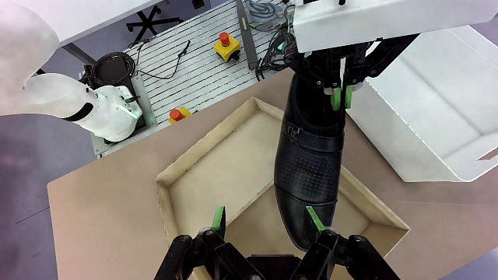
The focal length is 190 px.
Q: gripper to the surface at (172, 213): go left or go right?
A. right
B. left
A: B
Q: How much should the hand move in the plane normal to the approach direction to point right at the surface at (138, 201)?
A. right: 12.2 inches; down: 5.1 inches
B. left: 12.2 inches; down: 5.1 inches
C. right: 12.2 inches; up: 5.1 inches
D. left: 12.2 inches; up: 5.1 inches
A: B
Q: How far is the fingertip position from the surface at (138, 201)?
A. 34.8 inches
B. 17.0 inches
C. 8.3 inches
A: B
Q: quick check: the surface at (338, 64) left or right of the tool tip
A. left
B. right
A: B
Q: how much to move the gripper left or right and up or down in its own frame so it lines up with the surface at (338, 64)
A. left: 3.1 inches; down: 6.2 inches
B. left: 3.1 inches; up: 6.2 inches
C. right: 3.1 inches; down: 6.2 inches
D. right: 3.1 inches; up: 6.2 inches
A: D
